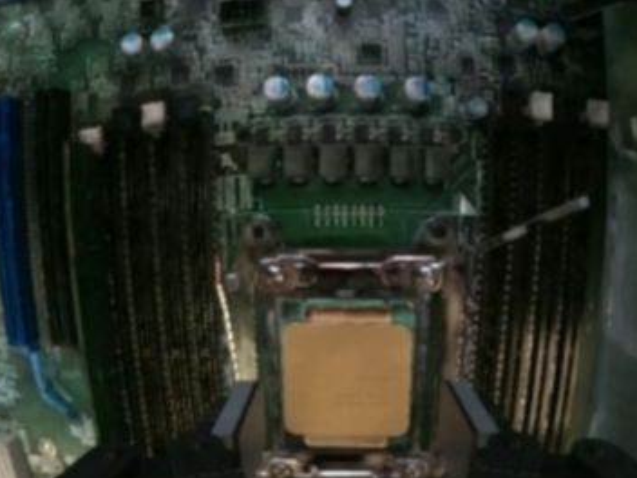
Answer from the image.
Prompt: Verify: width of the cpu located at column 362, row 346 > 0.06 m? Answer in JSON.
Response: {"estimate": false}

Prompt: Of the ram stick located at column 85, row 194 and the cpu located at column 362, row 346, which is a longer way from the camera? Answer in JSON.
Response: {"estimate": "cpu"}

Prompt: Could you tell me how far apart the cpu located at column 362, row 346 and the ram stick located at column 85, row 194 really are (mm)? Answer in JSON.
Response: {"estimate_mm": 100}

